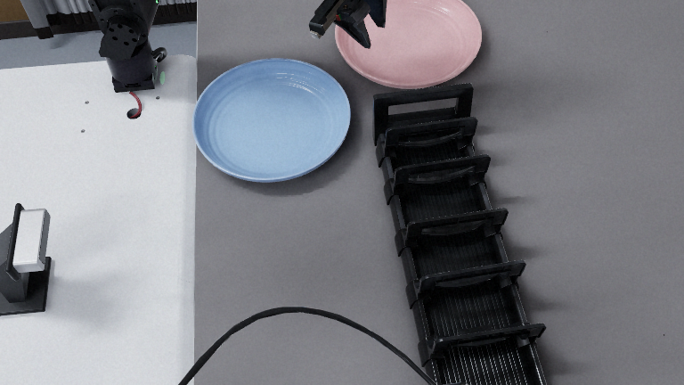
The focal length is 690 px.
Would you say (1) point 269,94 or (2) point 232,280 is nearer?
(2) point 232,280

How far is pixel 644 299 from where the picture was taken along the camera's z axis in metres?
0.74

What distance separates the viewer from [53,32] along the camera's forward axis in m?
2.08

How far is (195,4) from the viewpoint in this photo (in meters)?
2.02

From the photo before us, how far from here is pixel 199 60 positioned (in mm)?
955

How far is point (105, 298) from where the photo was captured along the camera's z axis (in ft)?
2.45

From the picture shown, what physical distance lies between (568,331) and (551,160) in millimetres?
224

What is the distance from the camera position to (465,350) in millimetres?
703

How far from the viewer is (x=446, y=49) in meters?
0.95

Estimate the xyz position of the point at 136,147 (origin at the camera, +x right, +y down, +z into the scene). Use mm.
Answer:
(-258, -56, 865)

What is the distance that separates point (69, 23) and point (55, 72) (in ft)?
3.98

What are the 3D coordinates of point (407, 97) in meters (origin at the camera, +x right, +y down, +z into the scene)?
(0.077, -0.111, 0.809)

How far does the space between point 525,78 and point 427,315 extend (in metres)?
0.38

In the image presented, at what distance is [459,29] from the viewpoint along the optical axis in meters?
0.97

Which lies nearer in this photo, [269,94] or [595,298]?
[595,298]

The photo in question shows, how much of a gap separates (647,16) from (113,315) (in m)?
0.82

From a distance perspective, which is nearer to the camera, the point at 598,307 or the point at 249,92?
the point at 598,307
